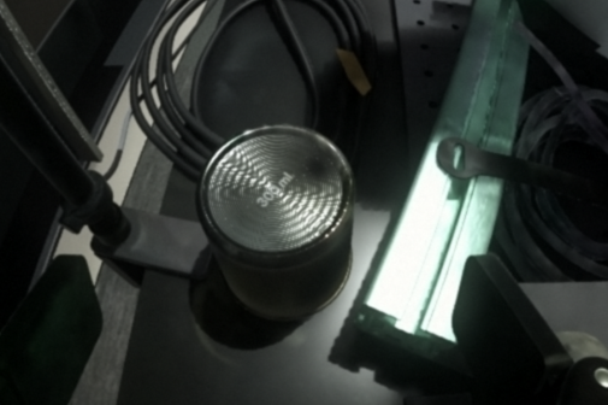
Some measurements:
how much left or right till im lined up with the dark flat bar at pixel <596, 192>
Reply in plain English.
Roughly 15.1 cm right for the dark flat bar at pixel <596, 192>.
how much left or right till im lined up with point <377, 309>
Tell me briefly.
Roughly 3.6 cm right for point <377, 309>.
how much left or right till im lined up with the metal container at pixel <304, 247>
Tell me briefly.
Roughly 0.9 cm right for the metal container.
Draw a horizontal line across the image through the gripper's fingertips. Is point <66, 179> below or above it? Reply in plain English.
Point <66, 179> appears above the gripper's fingertips in the image.
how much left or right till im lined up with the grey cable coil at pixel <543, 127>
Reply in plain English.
Roughly 14.1 cm right for the grey cable coil at pixel <543, 127>.
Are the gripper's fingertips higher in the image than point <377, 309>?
Yes.
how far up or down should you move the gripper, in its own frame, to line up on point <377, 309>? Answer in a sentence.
The gripper's vertical error to point <377, 309>, expressed in its own frame, is 4.0 cm down.
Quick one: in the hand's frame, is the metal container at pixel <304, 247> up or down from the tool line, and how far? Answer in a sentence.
The gripper's vertical error to the metal container at pixel <304, 247>, expressed in its own frame, is 1.6 cm down.
